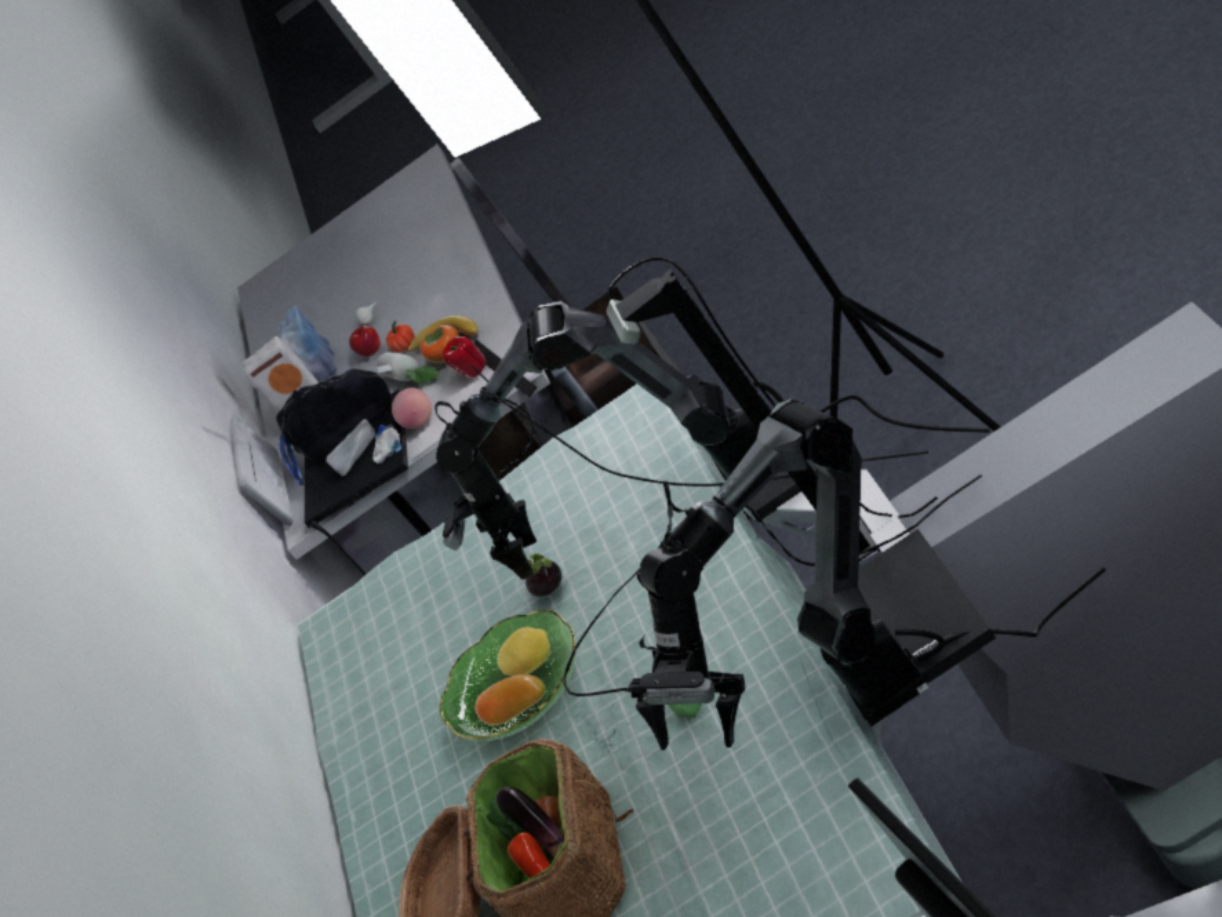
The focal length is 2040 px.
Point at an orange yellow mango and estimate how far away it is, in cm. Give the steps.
Pixel: (509, 705)
Edges: (478, 717), (537, 678)
Size in pixels = sqrt((537 - 478)^2 + (717 - 678)^2) = 71 px
True size ≈ 11.1 cm
Depth = focal length * true size / size in pixels = 2040 * 11.1 / 71 = 318.9 cm
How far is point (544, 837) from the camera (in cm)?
276.3
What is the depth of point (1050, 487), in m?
2.89
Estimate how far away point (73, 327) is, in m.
3.64
